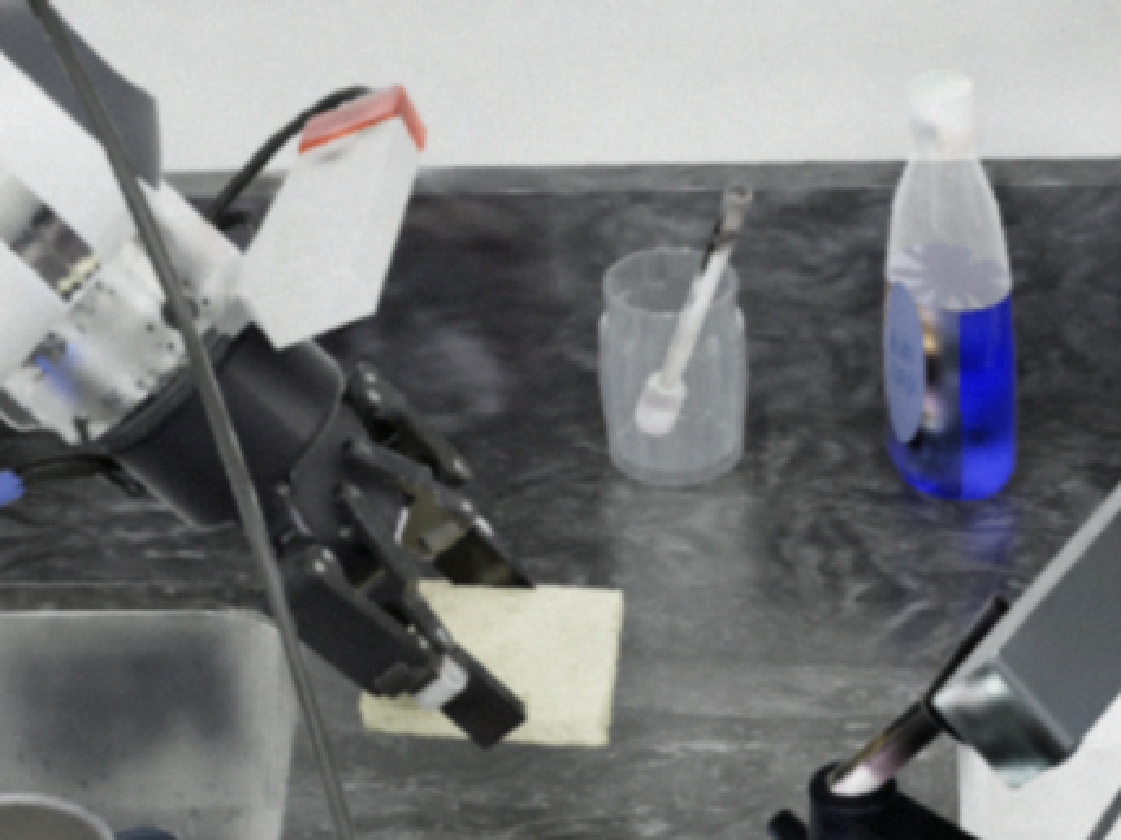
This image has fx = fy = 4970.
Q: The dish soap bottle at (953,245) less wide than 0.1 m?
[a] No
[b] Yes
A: [b] Yes
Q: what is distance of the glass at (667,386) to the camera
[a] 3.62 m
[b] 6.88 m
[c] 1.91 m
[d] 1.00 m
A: [c] 1.91 m
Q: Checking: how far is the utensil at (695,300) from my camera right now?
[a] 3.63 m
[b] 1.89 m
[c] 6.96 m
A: [b] 1.89 m
